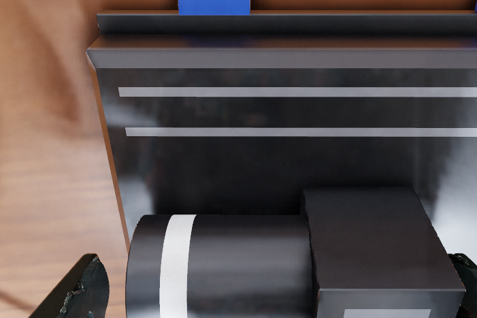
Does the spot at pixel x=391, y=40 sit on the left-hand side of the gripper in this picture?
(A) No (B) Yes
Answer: A
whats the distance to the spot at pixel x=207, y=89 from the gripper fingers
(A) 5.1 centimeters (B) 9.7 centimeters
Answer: A
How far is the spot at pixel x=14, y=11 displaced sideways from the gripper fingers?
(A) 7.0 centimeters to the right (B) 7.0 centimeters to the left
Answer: B
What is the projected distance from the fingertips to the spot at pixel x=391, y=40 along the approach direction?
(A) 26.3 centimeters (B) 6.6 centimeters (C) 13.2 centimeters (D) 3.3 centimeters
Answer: D
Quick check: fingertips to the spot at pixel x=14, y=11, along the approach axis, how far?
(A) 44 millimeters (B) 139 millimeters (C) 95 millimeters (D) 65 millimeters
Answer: A
